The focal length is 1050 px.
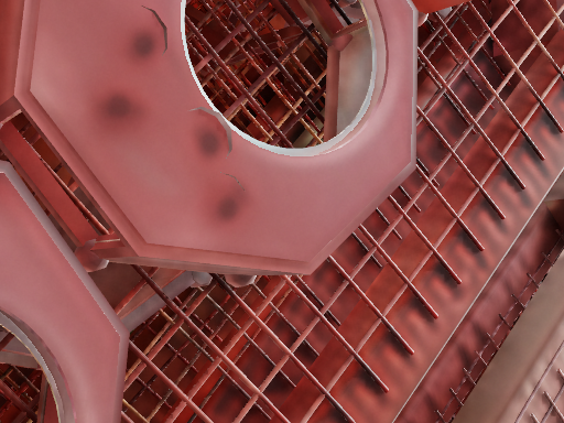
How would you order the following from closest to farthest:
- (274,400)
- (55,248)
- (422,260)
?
(55,248), (422,260), (274,400)

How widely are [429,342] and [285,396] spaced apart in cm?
6.5

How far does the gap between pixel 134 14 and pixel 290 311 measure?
6.44 inches

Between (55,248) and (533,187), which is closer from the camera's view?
(55,248)

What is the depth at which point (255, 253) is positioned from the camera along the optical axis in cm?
26.4

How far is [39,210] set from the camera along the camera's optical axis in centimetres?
23.7

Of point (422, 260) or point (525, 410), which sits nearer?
point (422, 260)

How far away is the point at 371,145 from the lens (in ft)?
0.946

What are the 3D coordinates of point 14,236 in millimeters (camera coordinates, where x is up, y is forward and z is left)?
(-5, 231, 59)

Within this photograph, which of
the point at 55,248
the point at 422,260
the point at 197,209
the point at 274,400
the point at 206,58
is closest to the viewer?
the point at 55,248

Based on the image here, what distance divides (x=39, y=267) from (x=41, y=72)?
4.5cm

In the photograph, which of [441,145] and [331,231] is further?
[441,145]

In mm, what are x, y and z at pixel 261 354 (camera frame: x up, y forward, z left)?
(-51, 378, 7)

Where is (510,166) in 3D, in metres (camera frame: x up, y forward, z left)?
(0.016, 0.376, -0.082)

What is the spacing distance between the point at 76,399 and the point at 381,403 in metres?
0.124

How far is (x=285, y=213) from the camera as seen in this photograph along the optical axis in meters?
0.271

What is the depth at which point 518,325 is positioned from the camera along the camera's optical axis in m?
0.489

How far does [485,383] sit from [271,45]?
19.5cm

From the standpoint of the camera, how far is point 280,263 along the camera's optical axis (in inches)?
10.60

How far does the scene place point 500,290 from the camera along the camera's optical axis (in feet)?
1.783

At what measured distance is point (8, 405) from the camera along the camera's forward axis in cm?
38.3

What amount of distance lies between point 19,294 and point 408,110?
4.85 inches

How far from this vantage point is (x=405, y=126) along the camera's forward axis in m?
0.295
